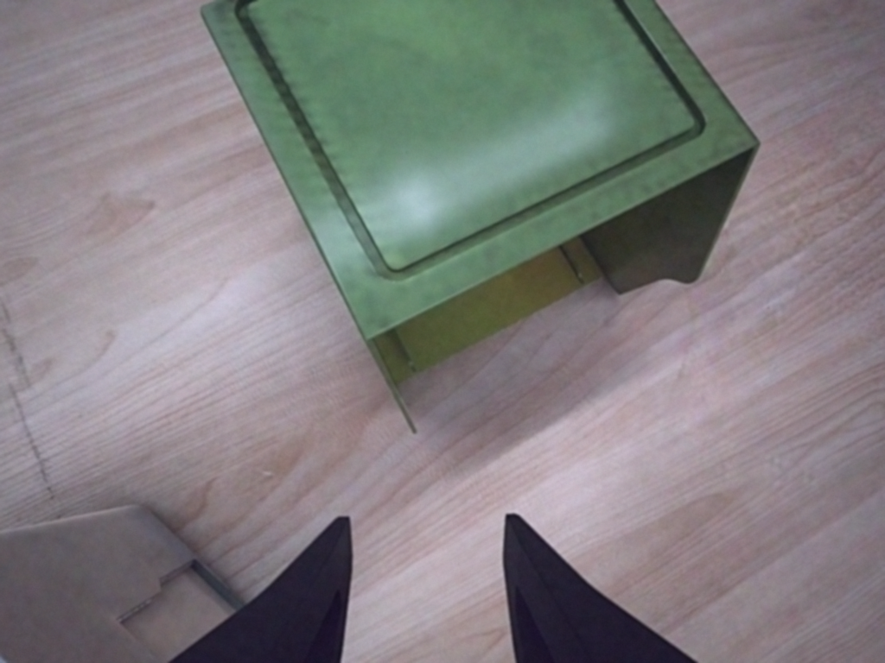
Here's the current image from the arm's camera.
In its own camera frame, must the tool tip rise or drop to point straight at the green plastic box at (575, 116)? Up
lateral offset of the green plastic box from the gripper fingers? 4.7 centimeters right
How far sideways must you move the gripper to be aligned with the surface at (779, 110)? 23.4 centimeters right
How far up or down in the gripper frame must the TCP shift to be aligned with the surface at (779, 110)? 11.9 centimeters up
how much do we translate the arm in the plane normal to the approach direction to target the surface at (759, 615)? 16.9 centimeters right; 13.5 centimeters down
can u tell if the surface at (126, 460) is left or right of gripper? Left
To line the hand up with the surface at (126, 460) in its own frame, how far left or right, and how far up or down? 15.4 centimeters left; 5.9 centimeters down
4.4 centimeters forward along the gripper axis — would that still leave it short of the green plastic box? Yep
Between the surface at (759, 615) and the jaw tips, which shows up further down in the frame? The surface at (759, 615)
